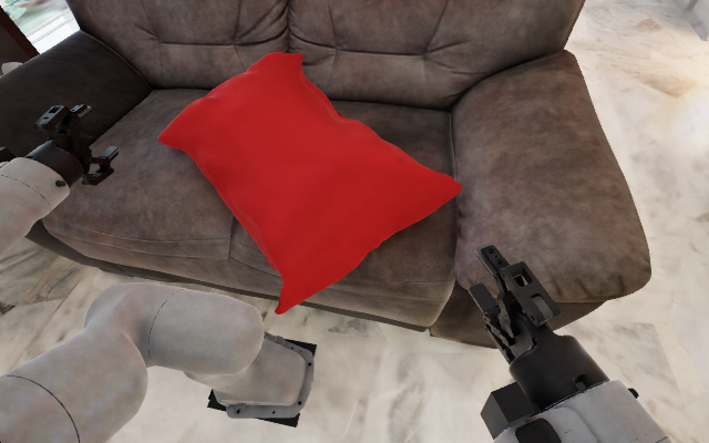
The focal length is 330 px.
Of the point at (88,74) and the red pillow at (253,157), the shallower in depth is the red pillow at (253,157).
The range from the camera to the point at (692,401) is 85 cm.
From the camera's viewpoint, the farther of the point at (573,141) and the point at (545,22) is the point at (545,22).
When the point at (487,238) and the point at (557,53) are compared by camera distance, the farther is the point at (557,53).
